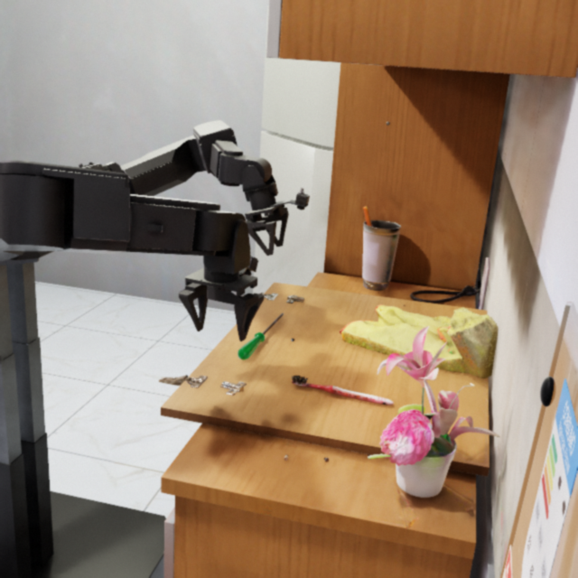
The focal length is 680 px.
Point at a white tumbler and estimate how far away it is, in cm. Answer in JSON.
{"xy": [376, 265], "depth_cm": 173.9}
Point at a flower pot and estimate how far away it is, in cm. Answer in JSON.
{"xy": [420, 442], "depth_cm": 87.8}
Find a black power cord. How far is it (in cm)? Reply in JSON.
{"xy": [469, 290], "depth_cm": 176.5}
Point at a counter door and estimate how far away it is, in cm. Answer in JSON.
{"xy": [170, 528], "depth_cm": 97.1}
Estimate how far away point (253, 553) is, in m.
0.948
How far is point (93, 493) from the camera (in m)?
2.382
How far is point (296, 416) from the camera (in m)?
1.085
